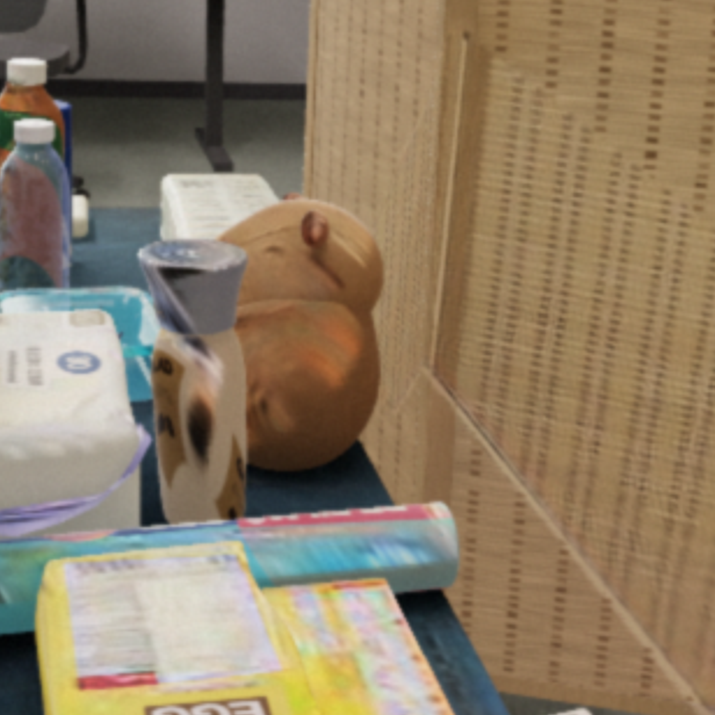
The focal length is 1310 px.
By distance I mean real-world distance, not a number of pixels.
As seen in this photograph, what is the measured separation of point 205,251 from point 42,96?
420mm

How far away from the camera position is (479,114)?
5.116 feet

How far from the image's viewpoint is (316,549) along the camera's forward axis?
68.2cm

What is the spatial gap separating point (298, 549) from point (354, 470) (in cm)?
18.2

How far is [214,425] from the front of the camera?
2.398ft

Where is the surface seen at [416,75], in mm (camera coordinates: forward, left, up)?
(1637, -75, 356)

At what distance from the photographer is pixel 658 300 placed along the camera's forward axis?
1586mm

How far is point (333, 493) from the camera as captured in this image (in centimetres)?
82.6

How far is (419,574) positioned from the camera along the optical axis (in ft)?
2.29

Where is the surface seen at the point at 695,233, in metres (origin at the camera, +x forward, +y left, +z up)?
(1.548, -0.405, 0.149)

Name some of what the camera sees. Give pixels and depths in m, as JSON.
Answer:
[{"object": "clear water bottle", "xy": [26, 210], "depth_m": 1.032}, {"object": "cream bottle", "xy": [200, 474], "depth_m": 0.739}]

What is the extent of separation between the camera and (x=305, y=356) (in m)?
0.81

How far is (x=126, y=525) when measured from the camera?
0.70m
